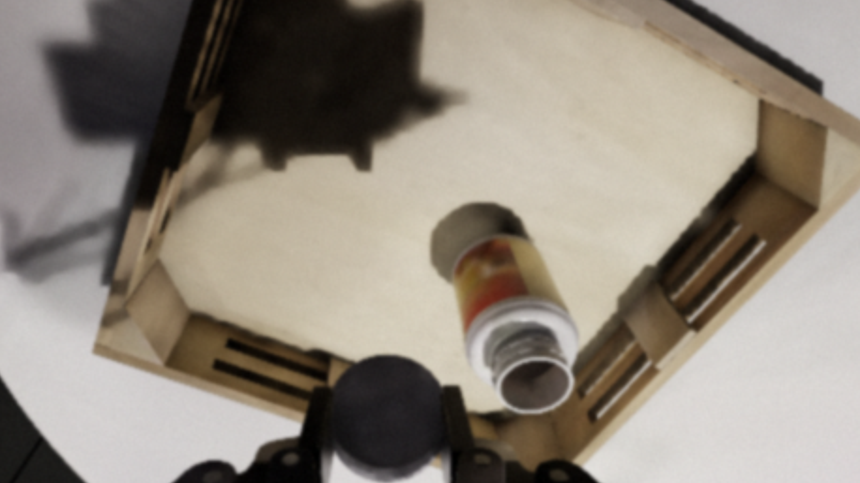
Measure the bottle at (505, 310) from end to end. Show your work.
True size ~ 9.9 cm
Edge pixels: (471, 242), (553, 407)
Size in pixels = sqrt((553 - 471)**2 + (407 - 242)**2) = 184 px
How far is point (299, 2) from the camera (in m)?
0.249
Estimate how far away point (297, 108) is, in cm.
27.3
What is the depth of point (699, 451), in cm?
40.5
